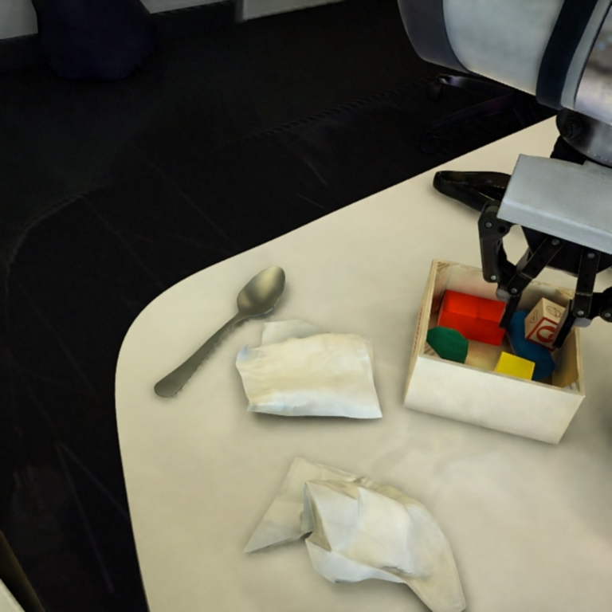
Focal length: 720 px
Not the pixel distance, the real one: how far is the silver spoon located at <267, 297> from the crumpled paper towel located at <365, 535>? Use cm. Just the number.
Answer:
27.3
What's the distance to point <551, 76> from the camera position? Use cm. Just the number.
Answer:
33.6
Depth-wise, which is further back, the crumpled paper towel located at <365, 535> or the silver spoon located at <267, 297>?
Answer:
silver spoon
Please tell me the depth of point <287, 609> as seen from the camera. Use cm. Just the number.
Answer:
47.4
